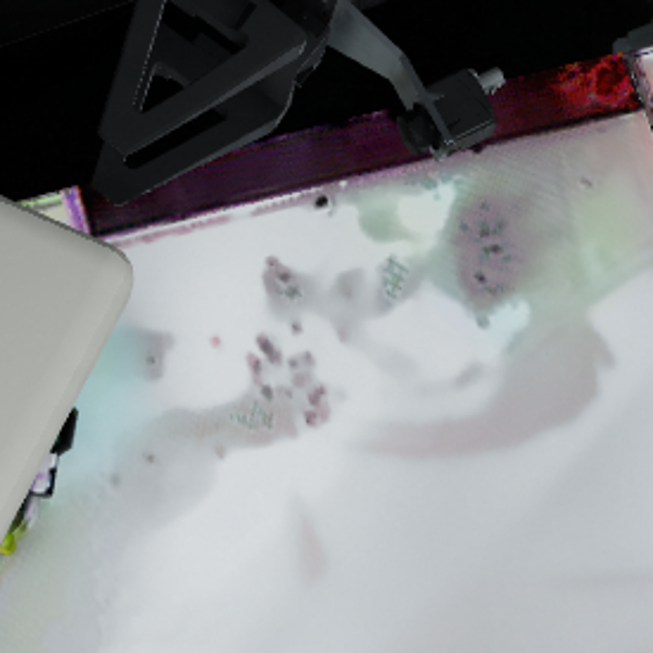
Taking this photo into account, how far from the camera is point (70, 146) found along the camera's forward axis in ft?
6.855

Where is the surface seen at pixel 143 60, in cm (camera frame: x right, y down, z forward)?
(-6.7, -9.8, 101.4)

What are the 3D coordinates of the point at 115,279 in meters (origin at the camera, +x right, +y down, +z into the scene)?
(-0.079, -0.018, 1.026)

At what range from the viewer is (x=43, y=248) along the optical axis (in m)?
1.023

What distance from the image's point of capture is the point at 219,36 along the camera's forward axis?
2.024 meters

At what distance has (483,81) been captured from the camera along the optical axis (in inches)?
42.24

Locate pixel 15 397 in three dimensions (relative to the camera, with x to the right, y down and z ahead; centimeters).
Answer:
(-11.4, 2.6, 100.9)

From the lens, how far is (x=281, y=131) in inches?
83.08

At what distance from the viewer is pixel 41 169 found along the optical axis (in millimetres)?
2083

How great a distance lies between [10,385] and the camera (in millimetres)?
1010

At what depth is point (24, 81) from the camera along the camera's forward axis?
6.372 ft

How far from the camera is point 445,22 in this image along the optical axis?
2.144 m
